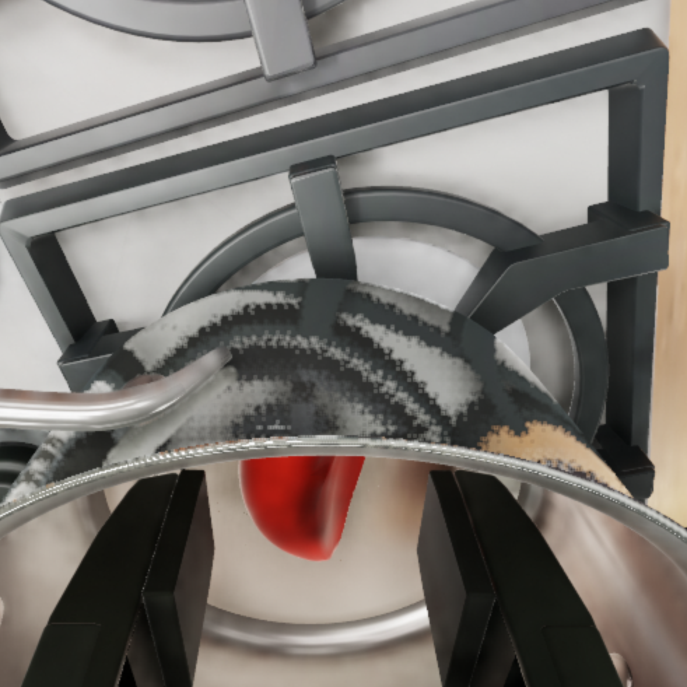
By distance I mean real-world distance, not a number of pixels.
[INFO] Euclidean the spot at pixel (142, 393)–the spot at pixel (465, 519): 0.060 metres
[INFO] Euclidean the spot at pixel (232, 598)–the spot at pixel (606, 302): 0.124 metres
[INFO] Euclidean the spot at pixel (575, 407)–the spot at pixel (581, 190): 0.051 metres
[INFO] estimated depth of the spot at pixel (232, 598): 0.153 metres
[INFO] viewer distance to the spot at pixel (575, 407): 0.142 metres
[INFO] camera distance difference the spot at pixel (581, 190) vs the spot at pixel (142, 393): 0.063 metres
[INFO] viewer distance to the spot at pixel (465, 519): 0.098 metres
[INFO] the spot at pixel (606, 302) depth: 0.142 metres
